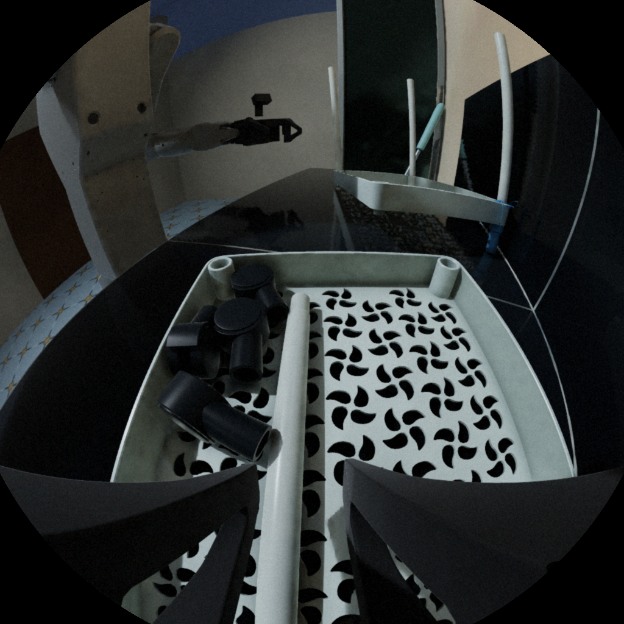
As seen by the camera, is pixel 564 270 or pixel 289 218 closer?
pixel 564 270

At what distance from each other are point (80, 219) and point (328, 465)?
0.686 m

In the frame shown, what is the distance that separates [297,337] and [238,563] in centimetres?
10.8

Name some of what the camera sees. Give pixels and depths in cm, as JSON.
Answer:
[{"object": "white perforated tray", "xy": [451, 204], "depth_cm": 22.2}, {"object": "white post", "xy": [506, 169], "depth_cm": 19.5}, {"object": "black castor", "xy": [232, 322], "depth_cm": 13.0}]

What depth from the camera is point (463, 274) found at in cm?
16.1

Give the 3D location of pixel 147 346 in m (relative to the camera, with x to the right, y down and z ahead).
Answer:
(-0.127, 0.027, 0.156)

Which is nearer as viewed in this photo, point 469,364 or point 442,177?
point 469,364

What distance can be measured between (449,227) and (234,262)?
327mm

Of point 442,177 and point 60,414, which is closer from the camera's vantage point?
point 60,414

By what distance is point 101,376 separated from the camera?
0.131m

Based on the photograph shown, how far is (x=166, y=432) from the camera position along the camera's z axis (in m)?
0.100

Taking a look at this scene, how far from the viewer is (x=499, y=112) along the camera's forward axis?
0.725 feet

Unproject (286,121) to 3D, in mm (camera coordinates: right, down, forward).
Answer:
(-65, -476, 473)

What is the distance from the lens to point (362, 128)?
88.2 cm

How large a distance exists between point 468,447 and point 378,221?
0.307 metres

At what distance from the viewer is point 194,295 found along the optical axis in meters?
0.147

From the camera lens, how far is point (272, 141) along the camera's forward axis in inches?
20.44

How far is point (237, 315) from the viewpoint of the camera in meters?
0.134
